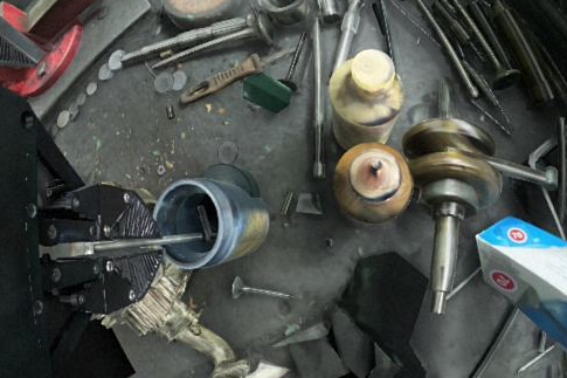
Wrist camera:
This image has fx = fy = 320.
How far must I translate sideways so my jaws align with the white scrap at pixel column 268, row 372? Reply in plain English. Compared with the fingertips, the white scrap at pixel column 268, row 372 sits off to the side by 7.0 centimeters to the right.
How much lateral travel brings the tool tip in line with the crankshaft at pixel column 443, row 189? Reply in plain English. In the left-right direction, the crankshaft at pixel column 443, row 189 is displaced from the claw by 20.7 centimeters to the right.
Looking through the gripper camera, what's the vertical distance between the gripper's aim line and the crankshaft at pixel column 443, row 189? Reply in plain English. In the wrist view, the vertical jog that puts the tool tip in line with the crankshaft at pixel column 443, row 189 is 4.0 centimeters up.
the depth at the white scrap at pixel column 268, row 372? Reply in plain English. The scene depth at the white scrap at pixel column 268, row 372 is 32.8 centimeters.
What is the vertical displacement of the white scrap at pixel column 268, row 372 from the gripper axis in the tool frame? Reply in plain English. In the tool frame, the up-or-down offset from the tool line to the white scrap at pixel column 268, row 372 is 14.3 centimeters down.
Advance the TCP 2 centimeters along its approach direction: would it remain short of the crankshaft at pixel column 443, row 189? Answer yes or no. yes
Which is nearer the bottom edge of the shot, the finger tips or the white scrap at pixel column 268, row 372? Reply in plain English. The white scrap at pixel column 268, row 372 is nearer the bottom of the shot than the finger tips.
